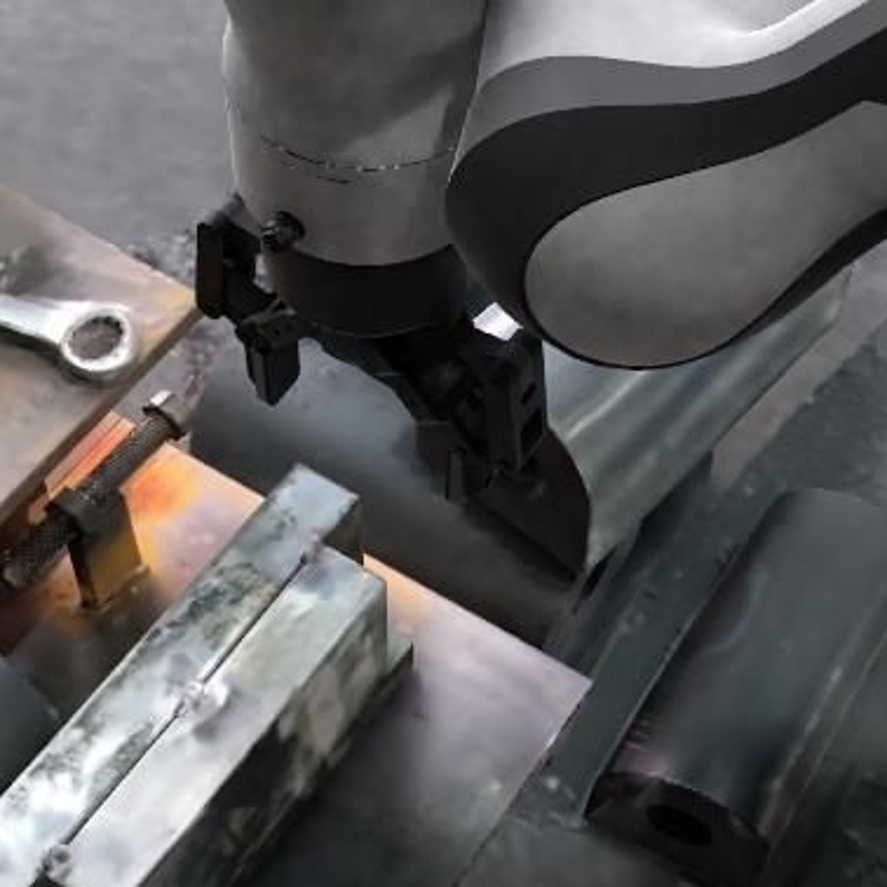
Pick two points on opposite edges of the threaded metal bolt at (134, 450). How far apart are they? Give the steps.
Real size ≈ 7.2 cm
Endpoints: (88, 497), (184, 401)
Size in the image = √((184 - 88)² + (497 - 401)²) = 136 px
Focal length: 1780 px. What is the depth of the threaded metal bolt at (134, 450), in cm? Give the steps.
Depth = focal length · real size / size in the image = 1780 · 7.2 / 136 = 94.2 cm
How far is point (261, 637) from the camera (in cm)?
81.7
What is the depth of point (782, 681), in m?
1.303
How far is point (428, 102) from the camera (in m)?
0.534
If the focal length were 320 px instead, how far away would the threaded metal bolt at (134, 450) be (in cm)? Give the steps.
Depth = focal length · real size / size in the image = 320 · 7.2 / 136 = 16.9 cm
